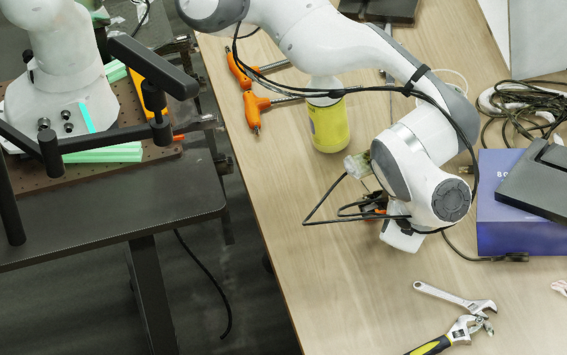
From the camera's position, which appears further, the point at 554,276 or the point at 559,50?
the point at 559,50

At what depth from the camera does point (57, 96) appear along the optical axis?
11.607 ft

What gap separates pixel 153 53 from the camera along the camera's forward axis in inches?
121.80

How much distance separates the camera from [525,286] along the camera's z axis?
10.940 feet

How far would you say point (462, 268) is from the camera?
3.378m

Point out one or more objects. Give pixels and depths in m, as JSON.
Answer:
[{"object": "silver adjustable wrench", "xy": [468, 304], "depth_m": 3.308}, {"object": "tangled black cables", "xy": [514, 98], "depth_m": 3.623}, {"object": "yellow black handled wrench", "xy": [433, 348], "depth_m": 3.240}]

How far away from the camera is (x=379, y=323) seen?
130.38 inches

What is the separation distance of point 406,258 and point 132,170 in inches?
20.65

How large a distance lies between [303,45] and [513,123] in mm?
511

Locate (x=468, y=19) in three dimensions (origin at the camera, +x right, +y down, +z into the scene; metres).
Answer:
(0.346, -0.295, 3.821)

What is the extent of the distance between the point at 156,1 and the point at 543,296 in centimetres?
103.8

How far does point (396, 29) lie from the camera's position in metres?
3.824

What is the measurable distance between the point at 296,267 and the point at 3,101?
0.653m

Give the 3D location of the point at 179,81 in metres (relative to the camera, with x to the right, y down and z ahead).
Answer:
(-0.155, -0.142, 3.037)

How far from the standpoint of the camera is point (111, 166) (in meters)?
3.582

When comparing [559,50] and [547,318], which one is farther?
[559,50]

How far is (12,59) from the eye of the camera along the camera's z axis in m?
3.835
